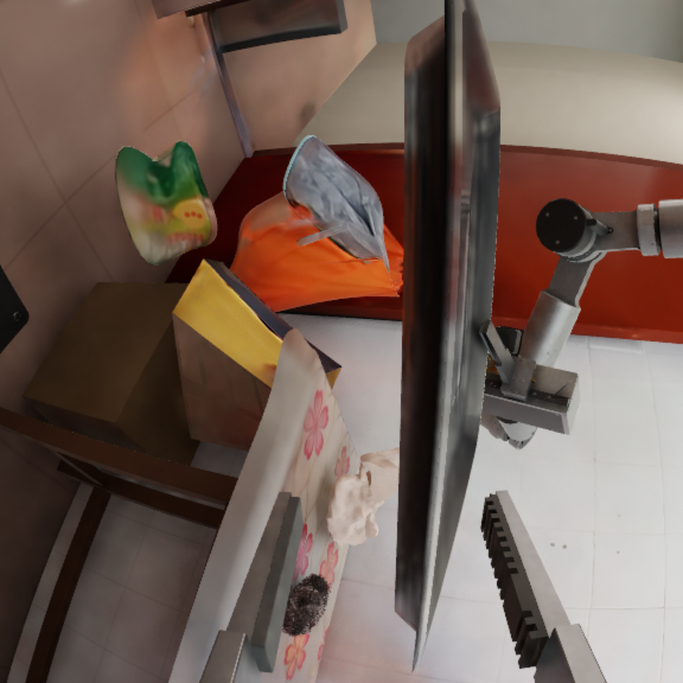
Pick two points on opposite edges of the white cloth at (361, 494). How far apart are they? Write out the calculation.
Actual size ~ 15.4 cm
Endpoints: (338, 544), (383, 450)
Size in pixels = sqrt((383 - 338)**2 + (544 - 450)**2) = 104 px
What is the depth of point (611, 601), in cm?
66.6
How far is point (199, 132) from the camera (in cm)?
131.8
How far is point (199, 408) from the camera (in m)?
0.870
